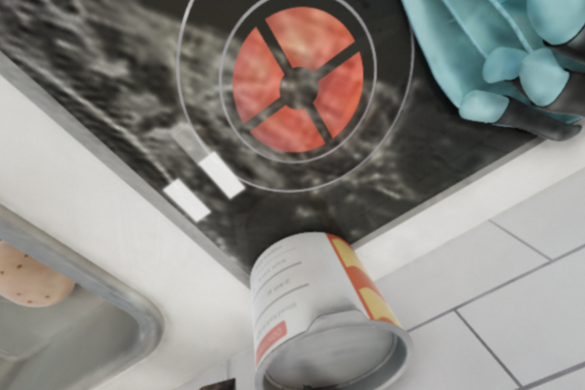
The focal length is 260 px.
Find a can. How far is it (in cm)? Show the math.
Pixel: (312, 305)
Endpoints: (252, 324), (395, 317)
Apparent span = sqrt((395 - 252)**2 + (324 - 317)**2) = 143 px
Real span ~ 5.8 cm
Depth = focal length * real span / apparent span = 260 * 5.8 / 143 = 10.5 cm
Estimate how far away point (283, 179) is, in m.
0.119
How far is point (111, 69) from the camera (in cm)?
9.0
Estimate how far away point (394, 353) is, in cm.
11.5
